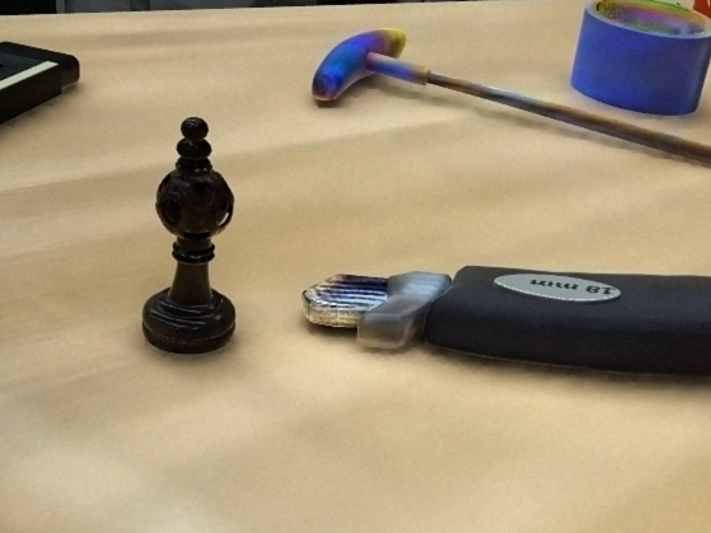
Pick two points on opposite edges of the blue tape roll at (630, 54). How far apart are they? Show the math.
Physical size ~ 8.4 cm
Edges: (577, 41), (708, 67)
Apparent size = sqrt((708 - 577)**2 + (67 - 41)**2) = 134 px
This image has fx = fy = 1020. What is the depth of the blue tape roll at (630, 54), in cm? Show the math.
Distance = focal length * physical size / apparent size = 1020 * 8.4 / 134 = 63.9 cm
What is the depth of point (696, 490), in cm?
29.5
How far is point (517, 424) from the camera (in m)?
0.31
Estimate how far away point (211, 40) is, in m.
0.61
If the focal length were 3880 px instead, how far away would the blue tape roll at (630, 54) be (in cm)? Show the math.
Distance = focal length * physical size / apparent size = 3880 * 8.4 / 134 = 243.2 cm
